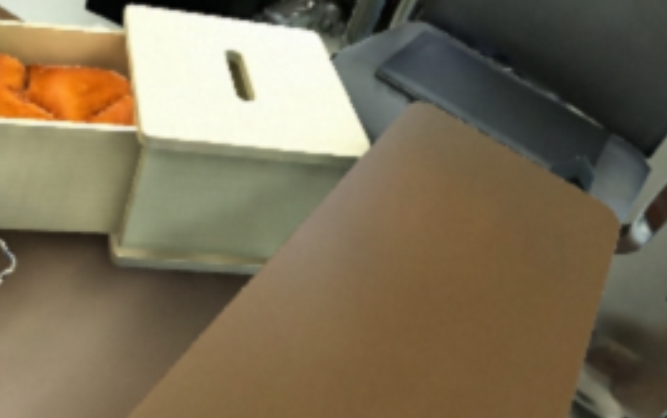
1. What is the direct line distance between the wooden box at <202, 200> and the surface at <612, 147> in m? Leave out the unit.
1.07
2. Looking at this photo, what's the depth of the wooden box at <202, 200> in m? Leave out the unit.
0.50
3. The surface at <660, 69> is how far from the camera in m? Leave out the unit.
1.39
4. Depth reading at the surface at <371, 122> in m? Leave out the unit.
1.25
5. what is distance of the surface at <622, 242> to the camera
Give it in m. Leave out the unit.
1.37
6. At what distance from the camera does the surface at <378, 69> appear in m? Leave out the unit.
1.29
